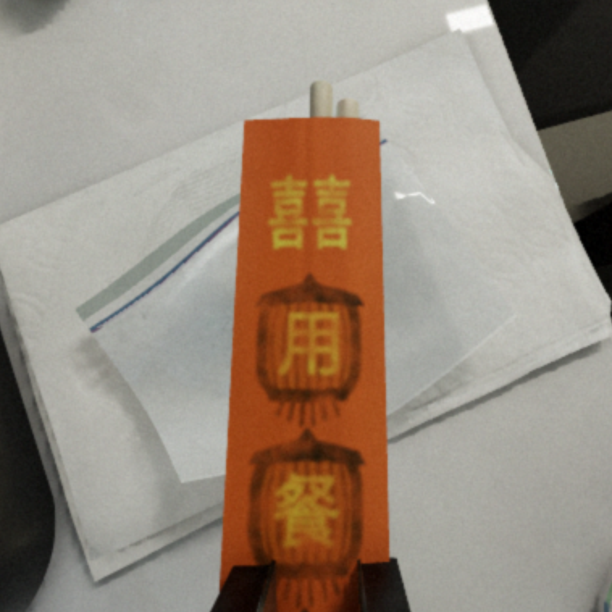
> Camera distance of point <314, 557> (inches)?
around 2.6 inches
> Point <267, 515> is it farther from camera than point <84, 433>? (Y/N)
N
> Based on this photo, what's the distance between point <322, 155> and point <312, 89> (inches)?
around 0.6 inches
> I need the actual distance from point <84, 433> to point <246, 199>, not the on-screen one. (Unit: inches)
around 7.1 inches
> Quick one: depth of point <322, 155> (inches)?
around 3.0 inches
